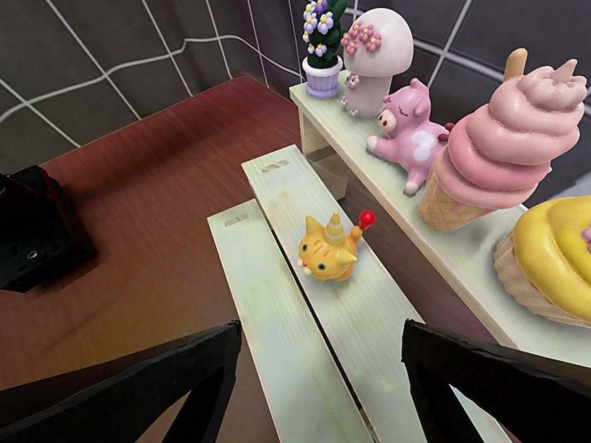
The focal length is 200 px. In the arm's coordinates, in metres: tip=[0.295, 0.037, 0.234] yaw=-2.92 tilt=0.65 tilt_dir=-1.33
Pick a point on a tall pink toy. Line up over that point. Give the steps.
Tall pink toy: at (465, 177)
Spot straight below the gripper: (320, 339)
Error right in the image ≈ 0.055 m
Error up in the image ≈ 0.052 m
Image right, in the arm's axes = (cos(yaw), sin(yaw)) = (cos(-2.92), sin(-2.92)) = (-0.976, -0.220)
Image up, in the arm's axes = (-sin(yaw), cos(yaw)) = (0.220, -0.976)
Move = error right × image right + error up × image up = 0.055 × (-0.976, -0.220) + 0.052 × (0.220, -0.976) = (-0.042, -0.063) m
Goal = tip + move = (0.295, 0.037) + (-0.042, -0.063) = (0.253, -0.026) m
Length of the move = √((-0.042)² + (-0.063)²) = 0.076 m
Lined up before moving (within 0.02 m)? 0.076 ≥ 0.02, so no
